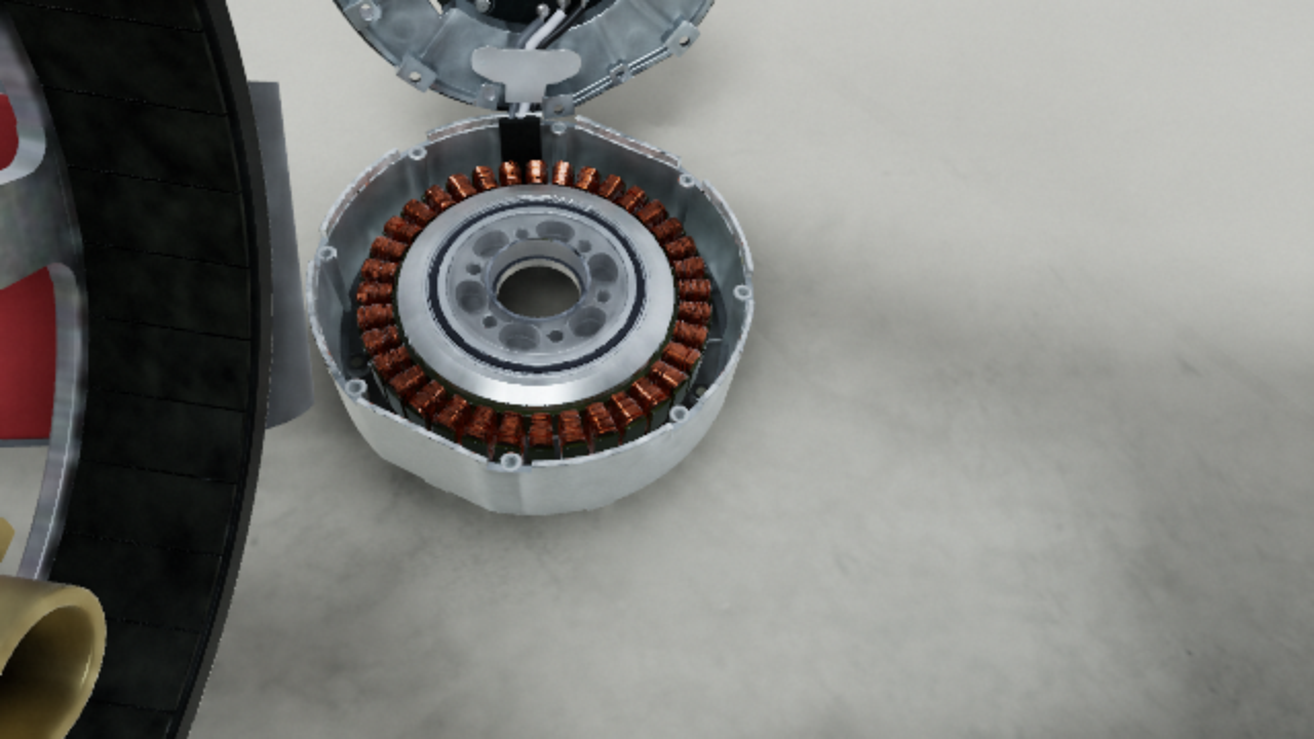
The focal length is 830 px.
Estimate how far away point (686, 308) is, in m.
0.187
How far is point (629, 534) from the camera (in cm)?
18.3
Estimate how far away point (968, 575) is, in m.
0.186
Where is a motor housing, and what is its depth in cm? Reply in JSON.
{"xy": [403, 339], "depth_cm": 17.8}
